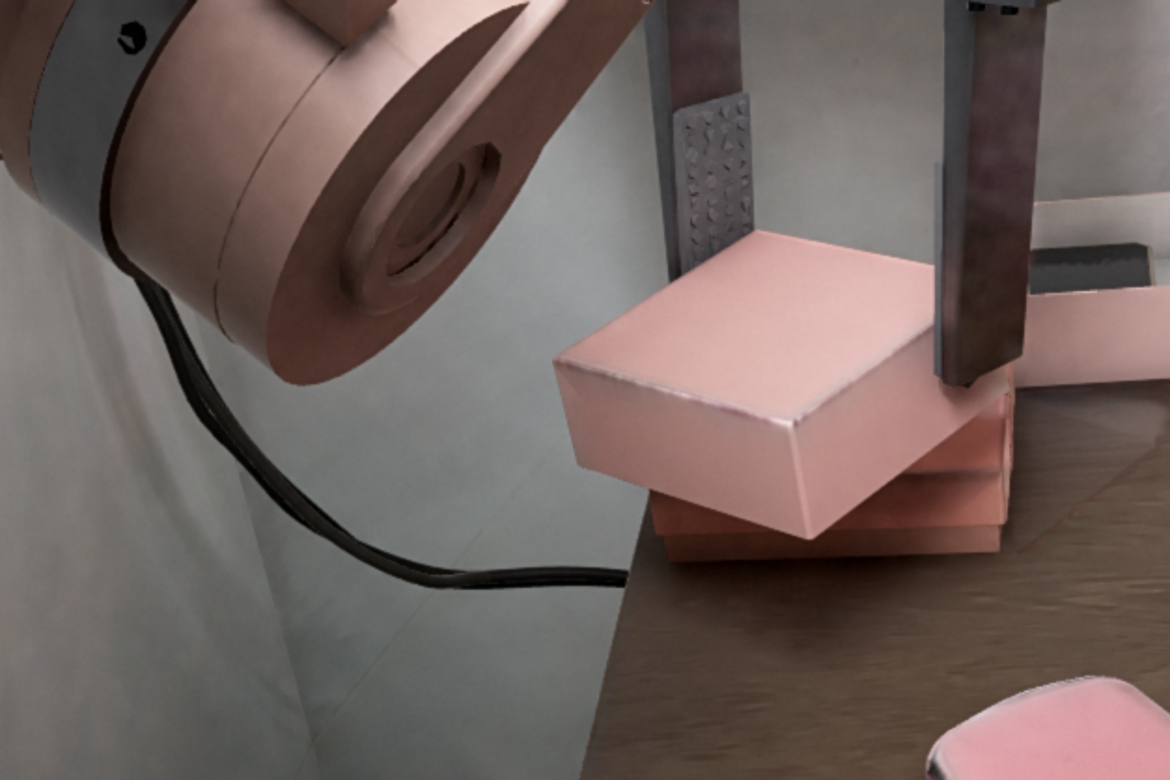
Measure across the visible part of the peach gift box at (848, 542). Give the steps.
True size ≈ 8.7 cm
Endpoints: (666, 548), (1002, 538)
Size in the image = √((1002 - 666)² + (548 - 538)²) = 336 px
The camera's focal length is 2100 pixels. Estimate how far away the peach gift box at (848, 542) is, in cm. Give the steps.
Depth = focal length · true size / size in the image = 2100 · 8.7 / 336 = 54.4 cm
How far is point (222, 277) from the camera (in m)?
0.280
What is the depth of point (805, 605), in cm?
53.2
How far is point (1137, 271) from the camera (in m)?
0.626
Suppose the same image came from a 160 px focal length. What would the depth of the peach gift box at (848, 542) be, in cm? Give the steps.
Depth = focal length · true size / size in the image = 160 · 8.7 / 336 = 4.1 cm
